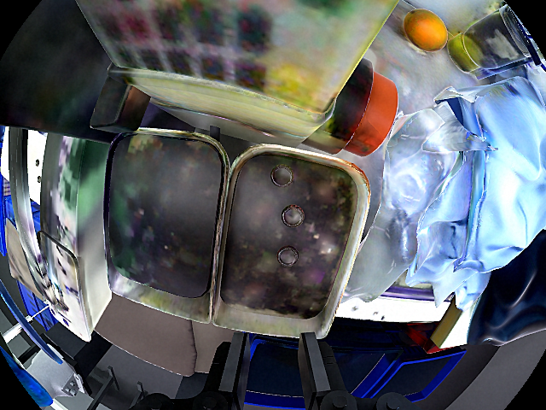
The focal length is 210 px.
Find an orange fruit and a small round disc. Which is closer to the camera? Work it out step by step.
Orange fruit: pixel (422, 29), depth ≈ 15.8 cm
Small round disc: pixel (288, 260), depth ≈ 13.1 cm
Compare the depths: 13.1 < 15.8
Answer: small round disc
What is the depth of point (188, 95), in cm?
8.8
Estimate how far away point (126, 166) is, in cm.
11.4
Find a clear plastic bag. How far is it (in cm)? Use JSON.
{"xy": [412, 178], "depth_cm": 18.1}
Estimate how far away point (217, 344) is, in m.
0.40
